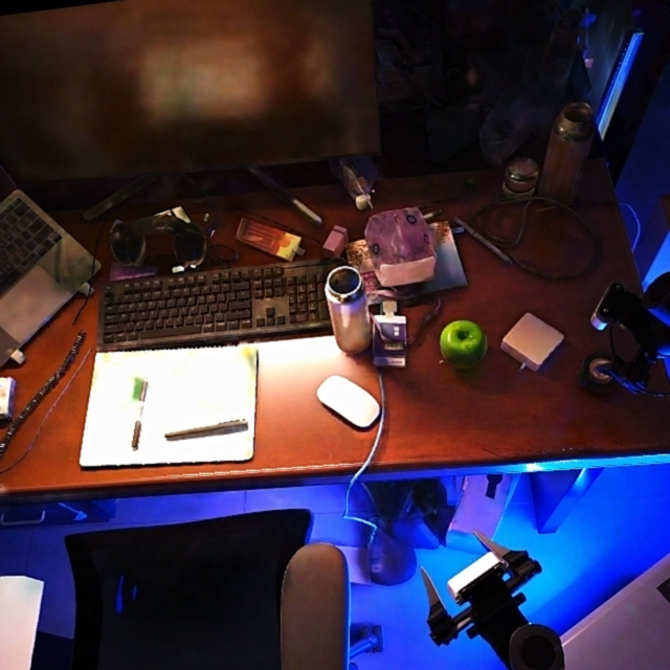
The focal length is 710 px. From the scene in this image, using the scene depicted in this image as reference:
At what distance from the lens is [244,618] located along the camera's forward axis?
1.356m

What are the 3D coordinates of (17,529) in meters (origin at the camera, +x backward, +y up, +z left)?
(-1.980, -0.543, 0.889)

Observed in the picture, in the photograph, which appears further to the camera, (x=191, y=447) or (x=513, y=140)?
(x=513, y=140)

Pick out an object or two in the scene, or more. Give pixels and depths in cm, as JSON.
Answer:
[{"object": "white power adapter", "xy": [527, 339], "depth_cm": 121.8}, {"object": "thermos bottle", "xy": [353, 317], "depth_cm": 115.7}, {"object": "white notebook", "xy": [210, 388], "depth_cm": 125.9}, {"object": "id badge", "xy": [383, 356], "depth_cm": 125.7}, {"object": "pink tissue pack", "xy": [385, 237], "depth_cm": 129.2}, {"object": "black keyboard", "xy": [170, 319], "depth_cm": 131.4}]

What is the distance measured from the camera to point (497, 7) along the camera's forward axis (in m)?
1.585

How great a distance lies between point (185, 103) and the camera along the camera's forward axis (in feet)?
3.950

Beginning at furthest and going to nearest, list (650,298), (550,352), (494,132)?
(494,132) > (550,352) > (650,298)

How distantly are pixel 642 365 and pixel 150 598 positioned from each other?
3.315 ft

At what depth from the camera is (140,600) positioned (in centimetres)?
139.8

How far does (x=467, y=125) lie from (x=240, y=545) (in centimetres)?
98.7

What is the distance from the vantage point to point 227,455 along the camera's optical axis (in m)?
1.200

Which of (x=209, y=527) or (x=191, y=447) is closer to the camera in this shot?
(x=191, y=447)

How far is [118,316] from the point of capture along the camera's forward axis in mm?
1329

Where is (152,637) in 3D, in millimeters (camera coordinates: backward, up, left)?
(-1364, -582, 352)

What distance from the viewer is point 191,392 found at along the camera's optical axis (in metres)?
1.261

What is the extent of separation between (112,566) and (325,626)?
0.540 meters

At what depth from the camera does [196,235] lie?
135.1 centimetres

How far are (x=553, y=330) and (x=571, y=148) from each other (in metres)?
0.321
